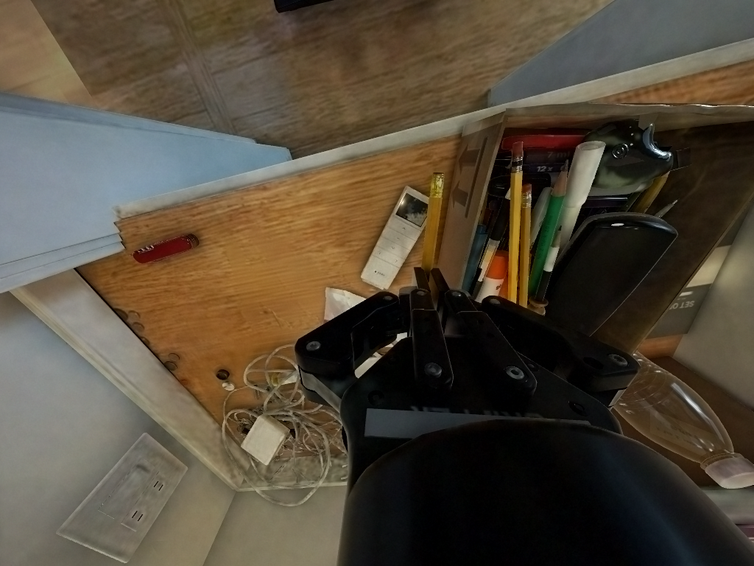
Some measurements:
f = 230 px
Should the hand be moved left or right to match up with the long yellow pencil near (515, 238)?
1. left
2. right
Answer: 2. right
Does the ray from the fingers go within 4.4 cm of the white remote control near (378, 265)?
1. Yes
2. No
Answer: 2. No
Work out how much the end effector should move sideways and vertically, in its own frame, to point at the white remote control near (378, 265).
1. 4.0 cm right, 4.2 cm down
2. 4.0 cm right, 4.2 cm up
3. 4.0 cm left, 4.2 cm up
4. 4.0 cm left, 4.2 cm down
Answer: 4. 4.0 cm left, 4.2 cm down
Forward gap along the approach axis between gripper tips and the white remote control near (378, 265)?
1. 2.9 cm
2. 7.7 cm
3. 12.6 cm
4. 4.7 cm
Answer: 3. 12.6 cm
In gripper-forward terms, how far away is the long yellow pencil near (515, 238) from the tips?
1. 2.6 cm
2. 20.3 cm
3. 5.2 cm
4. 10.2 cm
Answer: 3. 5.2 cm
